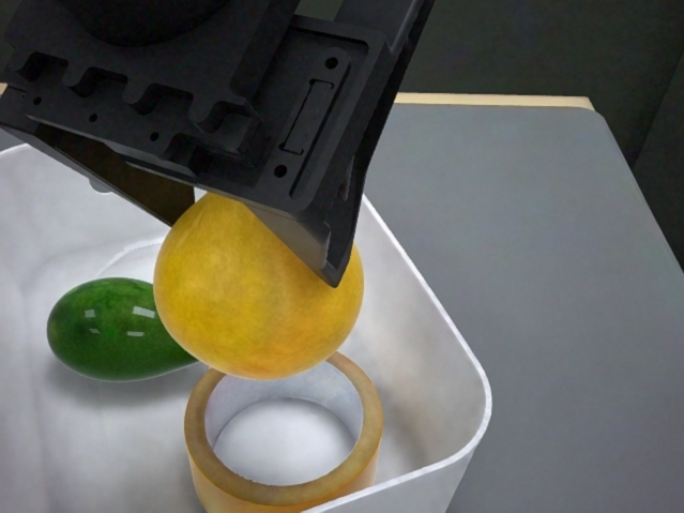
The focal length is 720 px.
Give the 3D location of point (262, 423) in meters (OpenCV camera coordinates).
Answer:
(-0.043, 0.090, 0.389)

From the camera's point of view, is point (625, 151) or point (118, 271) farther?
point (625, 151)

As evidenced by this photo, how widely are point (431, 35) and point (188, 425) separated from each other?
2.403 ft

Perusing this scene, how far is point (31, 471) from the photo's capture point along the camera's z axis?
332 mm

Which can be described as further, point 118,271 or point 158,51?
point 118,271

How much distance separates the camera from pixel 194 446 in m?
0.334

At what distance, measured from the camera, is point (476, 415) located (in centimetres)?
30.7

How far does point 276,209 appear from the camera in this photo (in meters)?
0.168

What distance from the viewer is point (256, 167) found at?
17.1 centimetres

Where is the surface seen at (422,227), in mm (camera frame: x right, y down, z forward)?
(58, -21, 521)

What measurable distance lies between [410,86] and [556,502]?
725 mm

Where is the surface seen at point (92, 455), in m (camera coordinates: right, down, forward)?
(-0.128, 0.102, 0.371)

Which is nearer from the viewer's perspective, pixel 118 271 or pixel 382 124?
pixel 382 124

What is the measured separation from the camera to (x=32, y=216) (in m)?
0.441

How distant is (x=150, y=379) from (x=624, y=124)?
852 mm

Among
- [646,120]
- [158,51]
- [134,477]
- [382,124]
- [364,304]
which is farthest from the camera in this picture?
[646,120]

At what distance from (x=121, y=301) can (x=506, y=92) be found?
0.757 metres

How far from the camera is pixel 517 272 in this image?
0.490 meters

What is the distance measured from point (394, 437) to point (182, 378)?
0.124 meters

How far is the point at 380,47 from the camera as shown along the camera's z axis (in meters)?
0.173

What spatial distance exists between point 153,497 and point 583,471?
0.723 ft

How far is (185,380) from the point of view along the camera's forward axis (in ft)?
1.340

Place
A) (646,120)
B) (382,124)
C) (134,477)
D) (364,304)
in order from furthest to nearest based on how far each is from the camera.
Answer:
(646,120) > (364,304) > (134,477) > (382,124)
